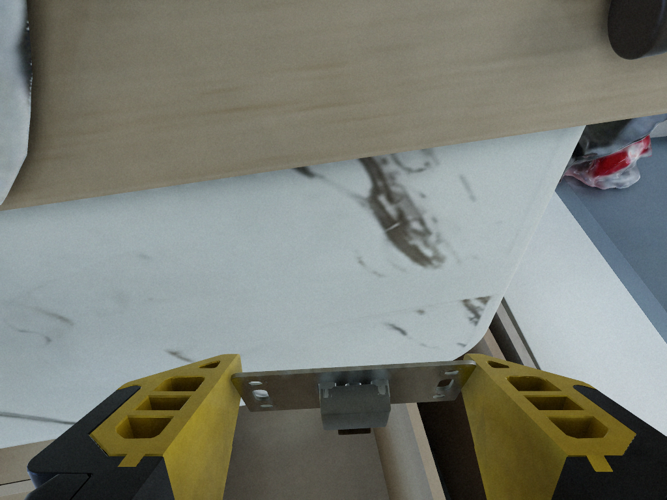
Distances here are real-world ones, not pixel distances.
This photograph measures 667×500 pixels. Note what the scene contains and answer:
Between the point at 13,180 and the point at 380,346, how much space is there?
0.243 meters

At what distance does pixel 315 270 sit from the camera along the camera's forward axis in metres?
0.243

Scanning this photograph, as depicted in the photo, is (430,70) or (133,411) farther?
(430,70)

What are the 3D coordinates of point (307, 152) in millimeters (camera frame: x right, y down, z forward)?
(-9, -35, 161)

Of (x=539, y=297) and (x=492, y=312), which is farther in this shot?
(x=539, y=297)

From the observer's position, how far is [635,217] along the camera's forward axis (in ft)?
3.460

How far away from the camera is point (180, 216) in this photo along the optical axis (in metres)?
0.197

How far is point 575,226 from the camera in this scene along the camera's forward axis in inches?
38.49

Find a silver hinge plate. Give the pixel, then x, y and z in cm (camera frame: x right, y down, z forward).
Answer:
[300,392], at (-1.1, 4.7, 14.9)

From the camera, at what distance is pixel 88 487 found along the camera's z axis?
7.9 centimetres

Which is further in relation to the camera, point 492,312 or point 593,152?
point 593,152

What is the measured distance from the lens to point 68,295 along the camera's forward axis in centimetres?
22.3

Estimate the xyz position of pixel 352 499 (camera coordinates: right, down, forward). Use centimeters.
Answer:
(4.3, 57.8, 104.7)

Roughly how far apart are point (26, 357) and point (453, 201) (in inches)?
9.82

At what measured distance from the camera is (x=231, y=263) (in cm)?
22.7

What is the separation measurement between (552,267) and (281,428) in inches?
29.57

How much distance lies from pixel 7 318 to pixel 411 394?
20.5 centimetres

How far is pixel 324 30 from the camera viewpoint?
0.130 meters
